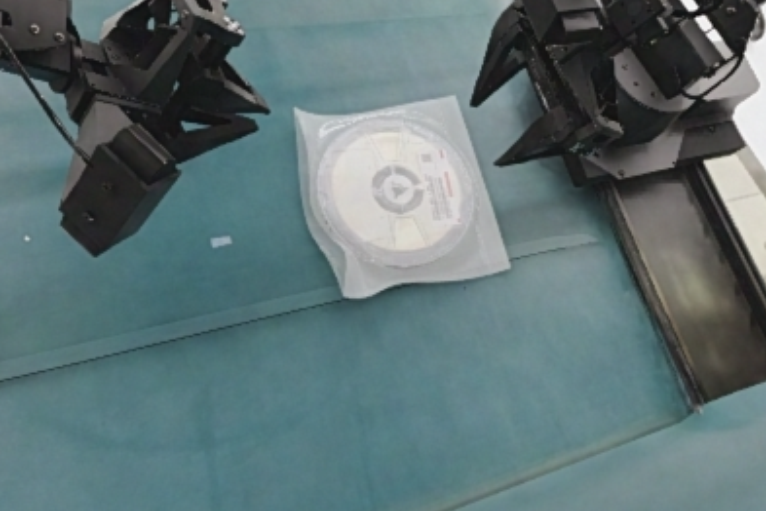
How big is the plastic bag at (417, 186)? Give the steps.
Actual size ≈ 21.3 cm
Endpoints: (304, 207), (481, 175)
Size in the image = sqrt((481 - 304)^2 + (207 - 175)^2) = 180 px
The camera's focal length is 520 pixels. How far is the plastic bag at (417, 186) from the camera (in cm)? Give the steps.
Depth = focal length * actual size / size in the image = 520 * 21.3 / 180 = 61.5 cm
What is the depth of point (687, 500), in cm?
39.7
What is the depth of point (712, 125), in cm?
70.0
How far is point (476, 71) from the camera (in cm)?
67.8
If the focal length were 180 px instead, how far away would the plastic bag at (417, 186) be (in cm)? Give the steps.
Depth = focal length * actual size / size in the image = 180 * 21.3 / 180 = 21.3 cm
